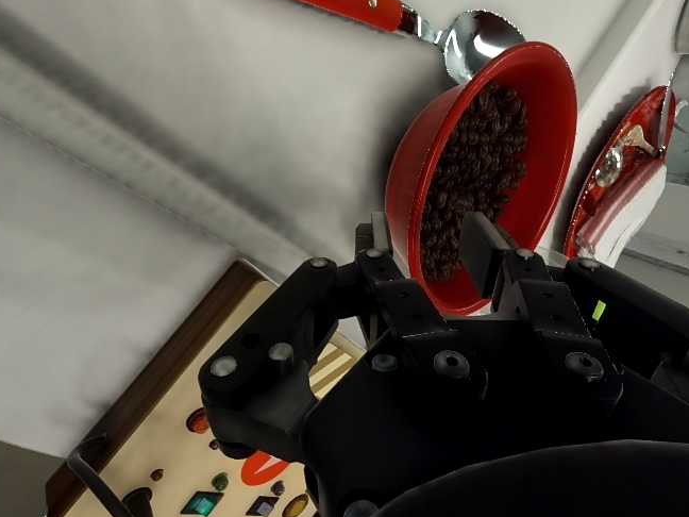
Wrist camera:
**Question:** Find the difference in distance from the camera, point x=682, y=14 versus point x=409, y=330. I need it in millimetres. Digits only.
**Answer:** 346

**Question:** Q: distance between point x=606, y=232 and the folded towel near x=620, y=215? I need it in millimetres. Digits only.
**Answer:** 29

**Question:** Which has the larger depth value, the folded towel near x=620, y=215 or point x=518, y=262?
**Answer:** folded towel near x=620, y=215

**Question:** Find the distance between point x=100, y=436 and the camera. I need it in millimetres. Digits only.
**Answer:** 171

